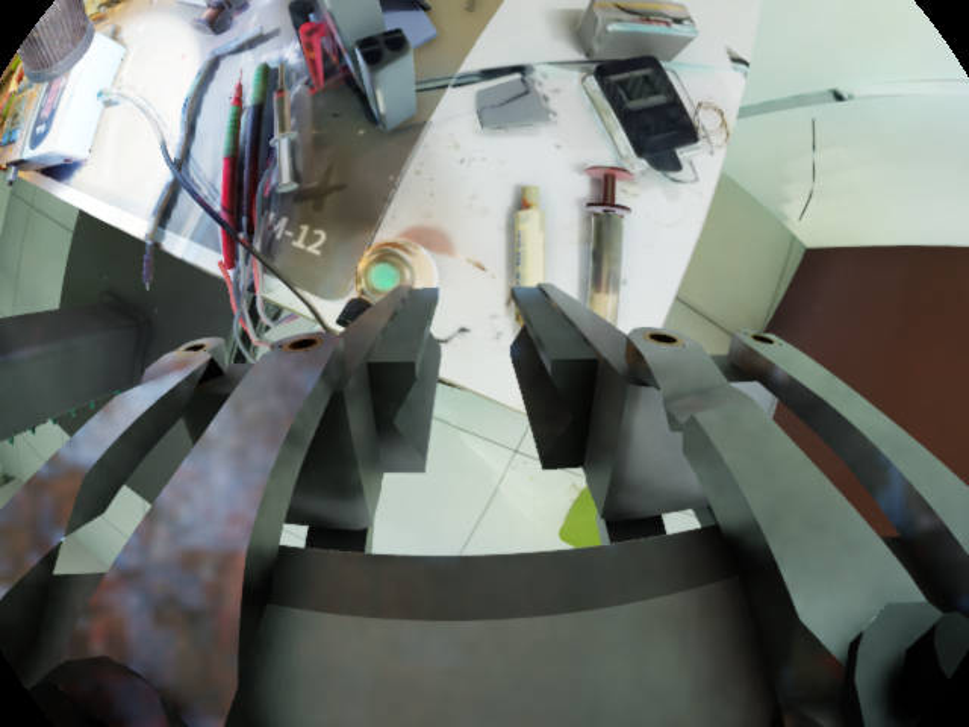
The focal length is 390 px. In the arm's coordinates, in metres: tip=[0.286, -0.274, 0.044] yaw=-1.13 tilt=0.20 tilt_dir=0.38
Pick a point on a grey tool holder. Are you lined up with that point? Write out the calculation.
Grey tool holder: pixel (365, 28)
Going straight down, the gripper lands at: (468, 304)
Gap right in the picture ~ -0.053 m
Gap up in the picture ~ 0.151 m
Picture right, in the arm's axes = (cos(yaw), sin(yaw)) = (cos(-1.13), sin(-1.13)) = (0.427, -0.904)
Picture up, in the arm's axes = (-sin(yaw), cos(yaw)) = (0.904, 0.427)
Move = gap right * picture right + gap up * picture up = -0.053 * (0.427, -0.904) + 0.151 * (0.904, 0.427) = (0.114, 0.112) m
Goal = tip + move = (0.286, -0.274) + (0.114, 0.112) = (0.400, -0.162) m
Length of the move = sqrt(0.114**2 + 0.112**2) = 0.160 m
Lined up (within 0.02 m)? 0.160 >= 0.02, so no
